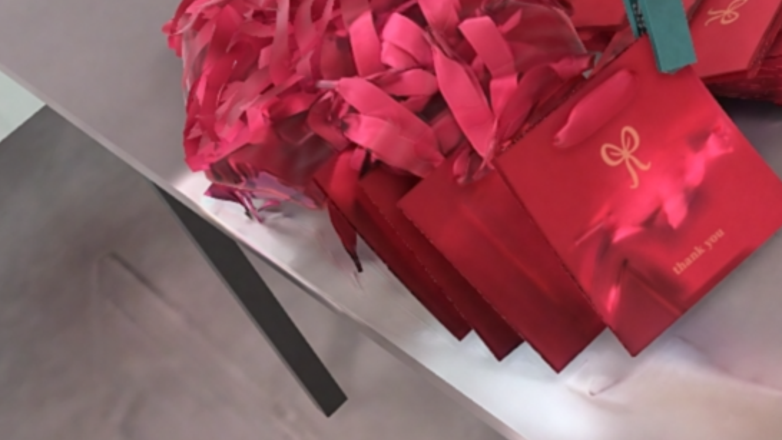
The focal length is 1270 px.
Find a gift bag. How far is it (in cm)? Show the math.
Location: (633, 218)
Endpoints: (568, 96), (718, 282)
Size in the image = √((718 - 568)² + (282 - 96)²) = 239 px
True size ≈ 14.2 cm
Distance from the camera = focal length × true size / size in the image = 1270 × 14.2 / 239 = 75.5 cm
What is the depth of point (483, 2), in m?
0.87
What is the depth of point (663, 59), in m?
0.74
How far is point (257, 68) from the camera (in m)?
0.97
